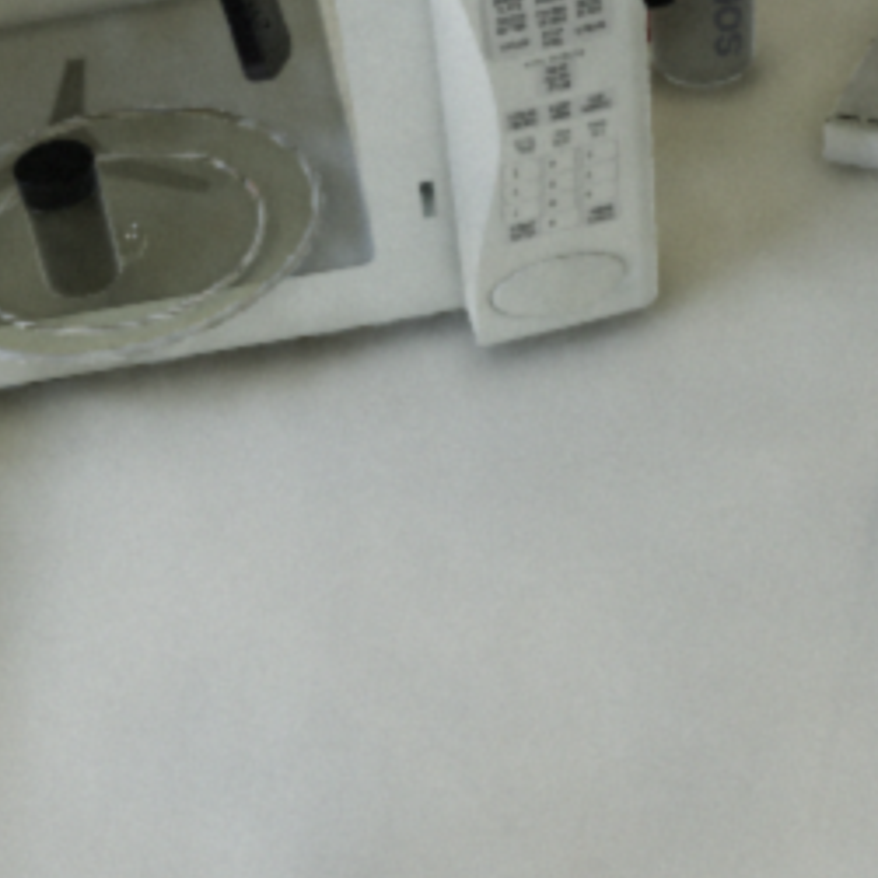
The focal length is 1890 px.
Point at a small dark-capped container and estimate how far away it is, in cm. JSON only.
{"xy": [89, 253], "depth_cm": 98.3}
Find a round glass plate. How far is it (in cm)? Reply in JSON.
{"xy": [215, 253], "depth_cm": 101.7}
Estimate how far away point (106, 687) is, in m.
0.87
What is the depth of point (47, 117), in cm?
117.8
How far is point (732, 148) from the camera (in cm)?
114.5
